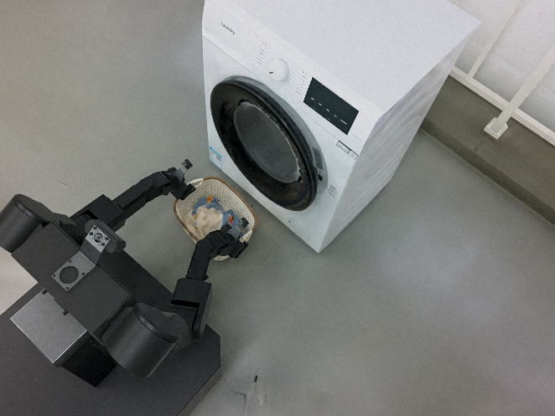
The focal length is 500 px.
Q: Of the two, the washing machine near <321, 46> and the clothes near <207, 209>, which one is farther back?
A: The clothes.
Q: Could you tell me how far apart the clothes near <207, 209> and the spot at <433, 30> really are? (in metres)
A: 0.99m.
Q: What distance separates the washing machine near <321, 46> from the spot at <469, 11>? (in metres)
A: 1.21m.
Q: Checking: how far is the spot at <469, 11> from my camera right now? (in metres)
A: 2.19m.
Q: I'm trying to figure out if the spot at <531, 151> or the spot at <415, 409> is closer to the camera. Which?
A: The spot at <415, 409>.
